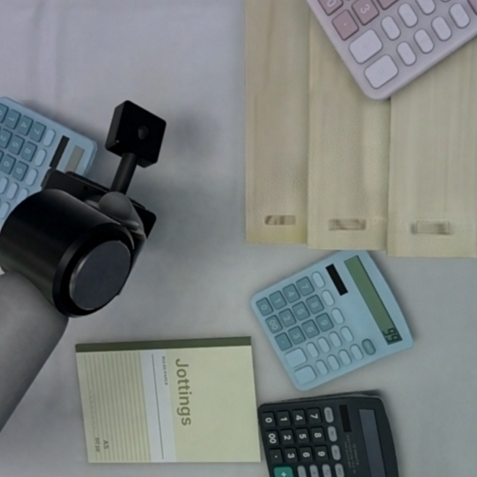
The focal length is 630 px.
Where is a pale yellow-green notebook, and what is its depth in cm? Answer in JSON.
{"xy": [169, 411], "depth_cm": 73.8}
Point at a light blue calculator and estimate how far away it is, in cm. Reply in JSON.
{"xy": [343, 291], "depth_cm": 66.3}
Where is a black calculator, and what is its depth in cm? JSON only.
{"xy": [294, 433], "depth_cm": 70.5}
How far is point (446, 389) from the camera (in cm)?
68.4
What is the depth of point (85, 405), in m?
0.76
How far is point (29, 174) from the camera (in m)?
0.64
